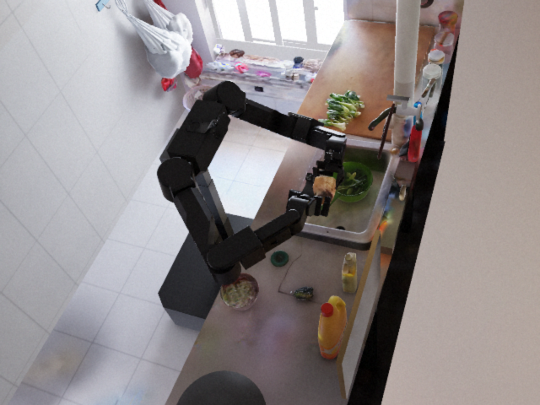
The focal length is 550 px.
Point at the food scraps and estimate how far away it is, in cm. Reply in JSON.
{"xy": [245, 290], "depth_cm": 196.9}
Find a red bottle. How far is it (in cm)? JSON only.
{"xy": [414, 147], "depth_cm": 216.6}
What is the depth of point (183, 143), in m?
1.910
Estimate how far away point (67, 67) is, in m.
2.736
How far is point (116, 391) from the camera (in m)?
2.756
